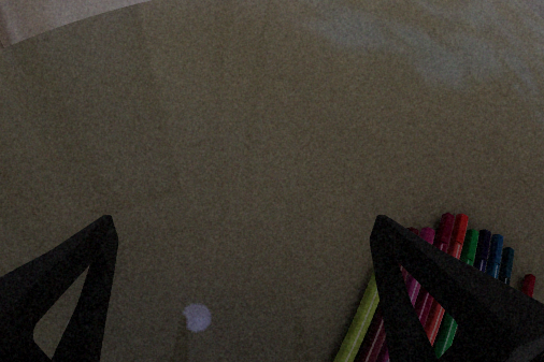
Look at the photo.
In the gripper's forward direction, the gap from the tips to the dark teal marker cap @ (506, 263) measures 0.03m.
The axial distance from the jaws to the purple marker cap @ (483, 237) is 0.06m.
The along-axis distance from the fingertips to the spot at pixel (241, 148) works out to 0.14m.
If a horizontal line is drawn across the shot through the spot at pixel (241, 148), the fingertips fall below it.
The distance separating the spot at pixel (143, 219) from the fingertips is 0.13m.
